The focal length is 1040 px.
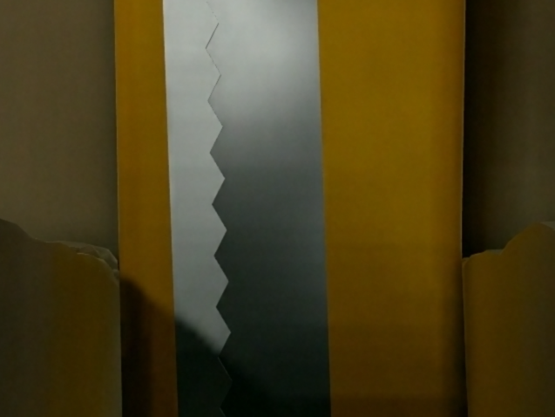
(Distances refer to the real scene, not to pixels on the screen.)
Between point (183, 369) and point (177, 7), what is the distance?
0.028 meters

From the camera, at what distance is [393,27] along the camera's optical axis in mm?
80

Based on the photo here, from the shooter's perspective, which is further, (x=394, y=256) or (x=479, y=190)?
(x=479, y=190)

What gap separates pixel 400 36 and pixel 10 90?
42mm

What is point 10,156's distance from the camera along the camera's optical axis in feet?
0.338

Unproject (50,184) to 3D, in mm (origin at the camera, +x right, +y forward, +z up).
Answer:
(-22, 103, 2)

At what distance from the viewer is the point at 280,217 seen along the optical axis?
0.267 feet

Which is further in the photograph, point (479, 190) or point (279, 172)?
point (479, 190)

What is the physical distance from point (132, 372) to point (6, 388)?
0.021m

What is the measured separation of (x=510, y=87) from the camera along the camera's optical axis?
0.100 meters

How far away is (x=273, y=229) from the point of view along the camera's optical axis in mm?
81

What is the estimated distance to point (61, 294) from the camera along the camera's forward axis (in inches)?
2.92

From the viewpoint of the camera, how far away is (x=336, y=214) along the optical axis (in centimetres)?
8.1

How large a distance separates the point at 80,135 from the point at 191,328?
2.9cm

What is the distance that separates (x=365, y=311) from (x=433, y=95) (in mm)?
18

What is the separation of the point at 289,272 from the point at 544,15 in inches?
1.53

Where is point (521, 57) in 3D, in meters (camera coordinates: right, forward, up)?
(0.024, 0.100, 0.015)

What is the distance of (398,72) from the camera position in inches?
3.16

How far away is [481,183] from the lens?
0.332 feet

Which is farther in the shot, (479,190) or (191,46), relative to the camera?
(479,190)

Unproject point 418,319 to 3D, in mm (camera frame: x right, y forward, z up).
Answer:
(11, 81, -9)
